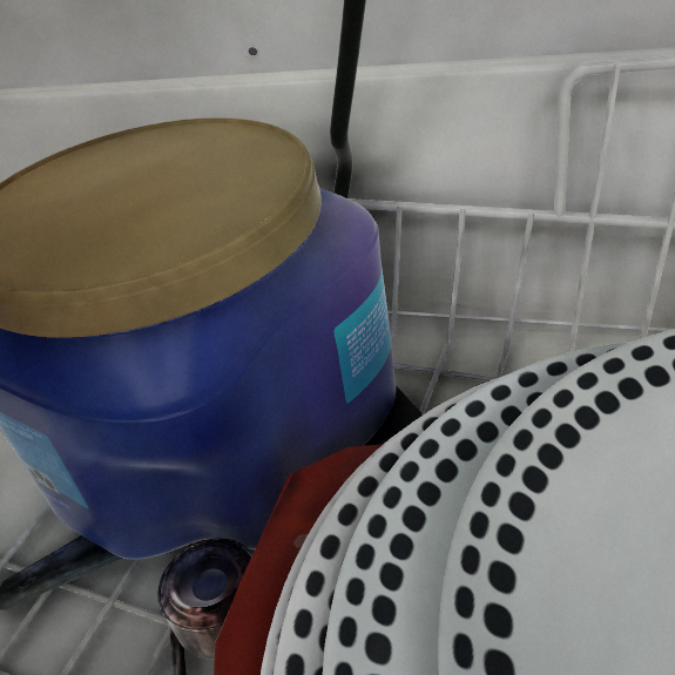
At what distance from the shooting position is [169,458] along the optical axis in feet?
0.847

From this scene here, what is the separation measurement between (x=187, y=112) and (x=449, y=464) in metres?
0.272

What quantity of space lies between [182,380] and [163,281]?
0.036 meters

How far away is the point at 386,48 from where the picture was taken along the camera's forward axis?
1.184 ft

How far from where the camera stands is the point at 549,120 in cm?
34.5

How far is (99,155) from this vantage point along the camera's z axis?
0.327 meters

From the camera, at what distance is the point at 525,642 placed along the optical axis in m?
0.175

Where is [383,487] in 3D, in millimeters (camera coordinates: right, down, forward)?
(15, 49, 230)

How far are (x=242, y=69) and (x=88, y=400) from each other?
22.9 cm

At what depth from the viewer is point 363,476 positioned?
0.241 m

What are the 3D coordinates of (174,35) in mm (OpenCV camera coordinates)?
(-92, -169, 393)

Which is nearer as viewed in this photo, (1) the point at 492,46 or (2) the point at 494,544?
(2) the point at 494,544

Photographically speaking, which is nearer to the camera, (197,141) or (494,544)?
(494,544)

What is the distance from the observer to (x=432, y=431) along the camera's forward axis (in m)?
0.247

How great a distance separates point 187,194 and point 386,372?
0.451 feet

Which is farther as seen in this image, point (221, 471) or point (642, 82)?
point (642, 82)

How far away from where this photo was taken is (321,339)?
0.987ft

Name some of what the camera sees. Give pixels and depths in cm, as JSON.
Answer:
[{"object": "black power cord", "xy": [351, 28], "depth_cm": 28.2}, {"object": "dish rack", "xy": [372, 204], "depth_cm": 38.0}]
